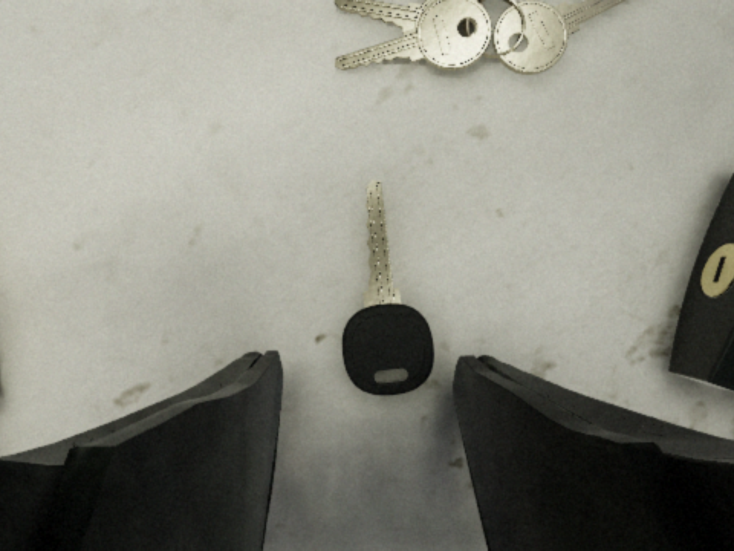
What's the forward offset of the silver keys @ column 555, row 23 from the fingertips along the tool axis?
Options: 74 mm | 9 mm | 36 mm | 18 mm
74 mm
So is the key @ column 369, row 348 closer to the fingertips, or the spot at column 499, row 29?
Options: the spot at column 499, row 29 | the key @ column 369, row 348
the key @ column 369, row 348
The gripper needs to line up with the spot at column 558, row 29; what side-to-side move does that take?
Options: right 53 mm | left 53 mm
right 53 mm
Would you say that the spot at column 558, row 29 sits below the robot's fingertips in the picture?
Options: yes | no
no
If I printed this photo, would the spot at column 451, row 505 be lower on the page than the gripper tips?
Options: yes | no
yes
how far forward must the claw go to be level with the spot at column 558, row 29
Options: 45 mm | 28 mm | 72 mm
72 mm
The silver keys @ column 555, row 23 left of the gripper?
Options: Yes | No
No
